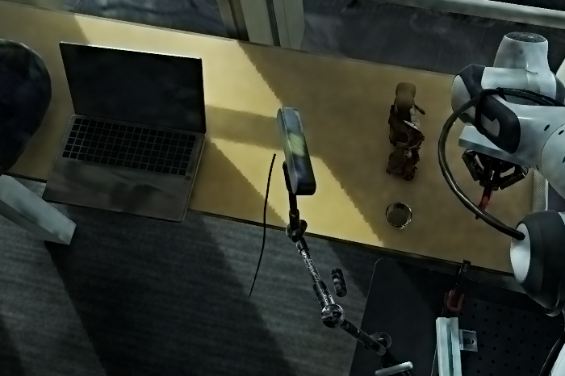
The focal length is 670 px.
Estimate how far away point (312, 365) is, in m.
2.075
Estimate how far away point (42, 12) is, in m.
1.754
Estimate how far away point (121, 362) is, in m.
2.106
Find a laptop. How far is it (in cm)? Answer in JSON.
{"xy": [150, 108], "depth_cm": 156.2}
